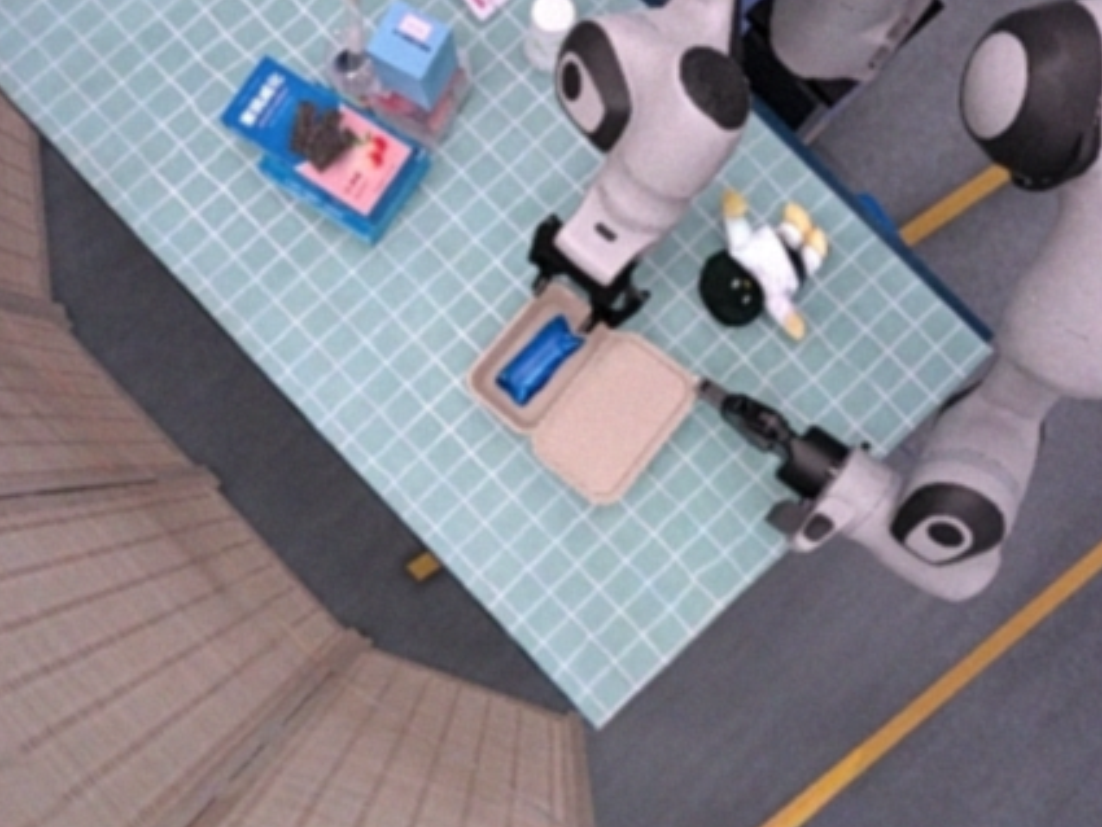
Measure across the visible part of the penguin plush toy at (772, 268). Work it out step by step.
Physical span ≈ 12.1 cm
Endpoints: (715, 252), (806, 278)
Apparent span = √((806 - 715)² + (278 - 252)²) = 95 px
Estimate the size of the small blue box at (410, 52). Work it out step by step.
Physical span ≈ 10.1 cm
Endpoints: (376, 32), (450, 75)
Apparent span = √((450 - 376)² + (75 - 32)²) = 86 px
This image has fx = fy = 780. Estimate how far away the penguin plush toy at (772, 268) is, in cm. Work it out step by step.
Depth = focal length × physical span / apparent span = 780 × 12.1 / 95 = 99.3 cm
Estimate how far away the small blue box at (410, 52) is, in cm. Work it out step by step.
Depth = focal length × physical span / apparent span = 780 × 10.1 / 86 = 91.6 cm
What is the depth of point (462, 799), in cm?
115.7
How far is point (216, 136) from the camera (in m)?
1.01
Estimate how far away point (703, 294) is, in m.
0.97
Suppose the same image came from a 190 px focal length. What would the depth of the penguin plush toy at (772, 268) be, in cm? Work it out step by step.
Depth = focal length × physical span / apparent span = 190 × 12.1 / 95 = 24.2 cm
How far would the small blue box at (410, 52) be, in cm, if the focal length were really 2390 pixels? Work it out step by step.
Depth = focal length × physical span / apparent span = 2390 × 10.1 / 86 = 280.7 cm
